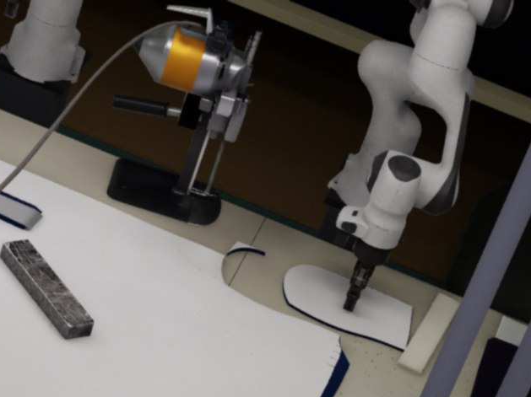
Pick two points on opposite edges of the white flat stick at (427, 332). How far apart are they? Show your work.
Real span ~ 5.0 cm
Edge pixels: (418, 327), (439, 339)
Span in the image = sqrt((439 - 418)**2 + (339 - 327)**2) = 24 px
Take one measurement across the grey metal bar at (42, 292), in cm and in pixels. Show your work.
Real span ~ 6.6 cm
Edge pixels: (33, 300), (59, 279)
Span in the image = sqrt((59 - 33)**2 + (300 - 279)**2) = 33 px
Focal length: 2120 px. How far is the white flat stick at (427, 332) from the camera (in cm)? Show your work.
Depth = focal length * real span / span in the image = 2120 * 5.0 / 24 = 441.7 cm
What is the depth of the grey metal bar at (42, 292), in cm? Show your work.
Depth = focal length * real span / span in the image = 2120 * 6.6 / 33 = 424.0 cm
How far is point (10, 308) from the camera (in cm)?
400.6
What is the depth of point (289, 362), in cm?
412.8
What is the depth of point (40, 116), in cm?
476.3
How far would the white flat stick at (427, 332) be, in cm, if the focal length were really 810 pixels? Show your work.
Depth = focal length * real span / span in the image = 810 * 5.0 / 24 = 168.8 cm
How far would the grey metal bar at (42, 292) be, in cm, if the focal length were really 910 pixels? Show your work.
Depth = focal length * real span / span in the image = 910 * 6.6 / 33 = 182.0 cm
